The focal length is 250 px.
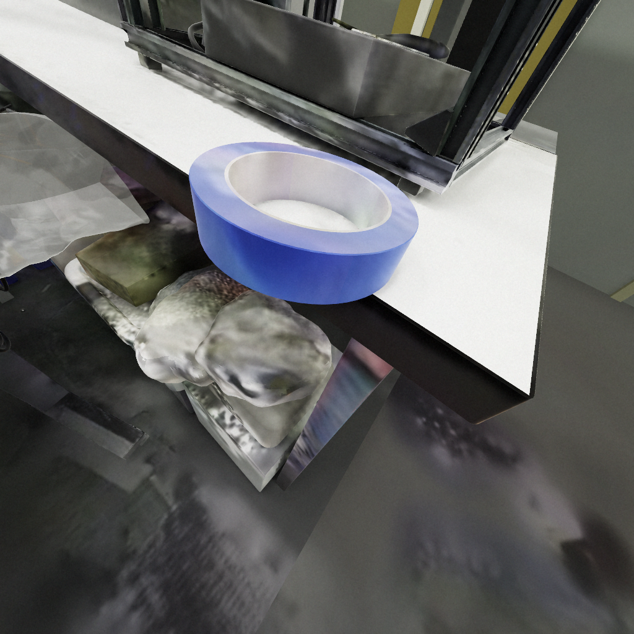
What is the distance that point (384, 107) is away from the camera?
0.723 ft

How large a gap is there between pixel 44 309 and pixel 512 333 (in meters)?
1.49

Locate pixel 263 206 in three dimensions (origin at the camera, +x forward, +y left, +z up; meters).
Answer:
(0.144, 0.031, 0.064)

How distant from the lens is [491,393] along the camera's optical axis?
0.10 meters

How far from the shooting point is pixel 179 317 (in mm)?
385

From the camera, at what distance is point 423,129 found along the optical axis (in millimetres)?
163

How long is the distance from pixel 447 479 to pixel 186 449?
917mm

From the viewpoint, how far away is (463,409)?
11.4 cm

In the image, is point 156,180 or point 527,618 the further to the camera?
point 527,618

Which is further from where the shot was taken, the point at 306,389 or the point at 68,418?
the point at 68,418

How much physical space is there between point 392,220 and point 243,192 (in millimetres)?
78

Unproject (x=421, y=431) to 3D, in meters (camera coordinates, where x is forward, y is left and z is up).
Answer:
(0.998, -0.422, -0.460)

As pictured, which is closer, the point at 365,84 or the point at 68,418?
the point at 365,84

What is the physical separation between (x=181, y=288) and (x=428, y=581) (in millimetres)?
1021

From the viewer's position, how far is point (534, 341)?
115 mm

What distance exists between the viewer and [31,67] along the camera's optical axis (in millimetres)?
217

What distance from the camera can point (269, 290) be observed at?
9.6cm
